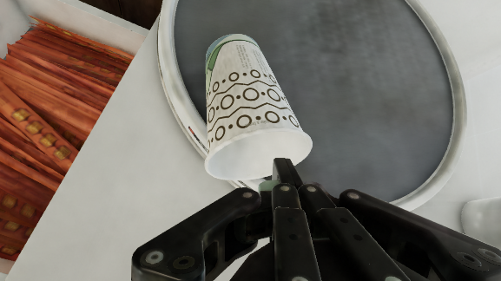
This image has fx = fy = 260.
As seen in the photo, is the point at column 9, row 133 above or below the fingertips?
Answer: above
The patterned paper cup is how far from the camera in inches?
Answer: 7.4
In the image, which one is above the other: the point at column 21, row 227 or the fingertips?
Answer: the fingertips
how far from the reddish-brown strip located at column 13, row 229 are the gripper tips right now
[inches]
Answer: 14.2
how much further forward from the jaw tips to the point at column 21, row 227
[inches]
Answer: 5.5
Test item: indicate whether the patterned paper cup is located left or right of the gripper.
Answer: left
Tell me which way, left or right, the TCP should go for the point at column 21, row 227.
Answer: left
